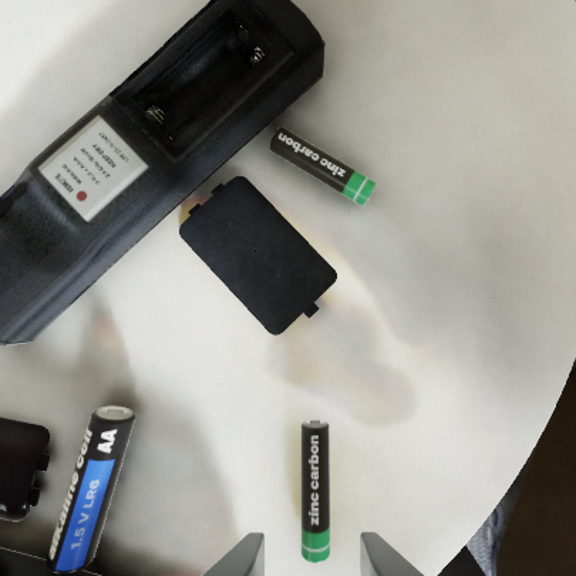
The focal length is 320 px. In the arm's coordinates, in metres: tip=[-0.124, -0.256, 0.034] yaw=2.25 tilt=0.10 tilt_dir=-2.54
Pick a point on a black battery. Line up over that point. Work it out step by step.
Black battery: at (316, 467)
Where the gripper would land: (311, 485)
Offset right in the image ≈ 0.001 m
Offset up in the image ≈ 0.007 m
Image right, in the arm's axes = (cos(yaw), sin(yaw)) = (cos(2.25), sin(2.25)) = (-0.628, 0.778)
Image up, in the arm's axes = (-sin(yaw), cos(yaw)) = (-0.778, -0.628)
Move = offset right * image right + offset up * image up = 0.001 * (-0.628, 0.778) + 0.007 * (-0.778, -0.628) = (-0.006, -0.004) m
Goal = tip + move = (-0.124, -0.256) + (-0.006, -0.004) = (-0.130, -0.260) m
Distance to move = sqrt((-0.006)^2 + (-0.004)^2) = 0.007 m
Lined up already (within 0.02 m)? 0.007 < 0.02, so yes
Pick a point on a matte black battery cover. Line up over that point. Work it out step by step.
Matte black battery cover: at (218, 238)
Where the gripper would land: (311, 485)
Offset right in the image ≈ -0.036 m
Offset up in the image ≈ 0.087 m
Image right, in the arm's axes = (cos(yaw), sin(yaw)) = (cos(2.25), sin(2.25)) = (-0.628, 0.778)
Image up, in the arm's axes = (-sin(yaw), cos(yaw)) = (-0.778, -0.628)
Move = offset right * image right + offset up * image up = -0.036 * (-0.628, 0.778) + 0.087 * (-0.778, -0.628) = (-0.045, -0.083) m
Goal = tip + move = (-0.124, -0.256) + (-0.045, -0.083) = (-0.169, -0.339) m
Distance to move = sqrt((-0.045)^2 + (-0.083)^2) = 0.094 m
Lined up already (within 0.02 m)? 0.094 >= 0.02, so no
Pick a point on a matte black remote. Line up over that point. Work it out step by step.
Matte black remote: at (46, 259)
Where the gripper would land: (311, 485)
Offset right in the image ≈ -0.090 m
Offset up in the image ≈ 0.076 m
Image right, in the arm's axes = (cos(yaw), sin(yaw)) = (cos(2.25), sin(2.25)) = (-0.628, 0.778)
Image up, in the arm's axes = (-sin(yaw), cos(yaw)) = (-0.778, -0.628)
Move = offset right * image right + offset up * image up = -0.090 * (-0.628, 0.778) + 0.076 * (-0.778, -0.628) = (-0.003, -0.118) m
Goal = tip + move = (-0.124, -0.256) + (-0.003, -0.118) = (-0.127, -0.374) m
Distance to move = sqrt((-0.003)^2 + (-0.118)^2) = 0.118 m
Lined up already (within 0.02 m)? 0.118 >= 0.02, so no
